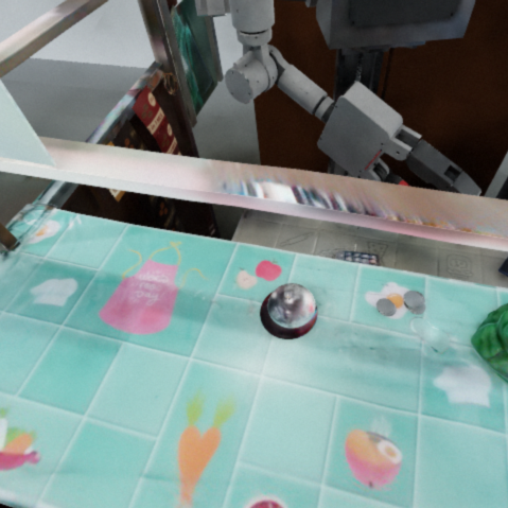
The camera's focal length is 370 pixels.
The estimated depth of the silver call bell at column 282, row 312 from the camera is 48.7 centimeters.
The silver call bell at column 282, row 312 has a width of 8.0 centimeters.
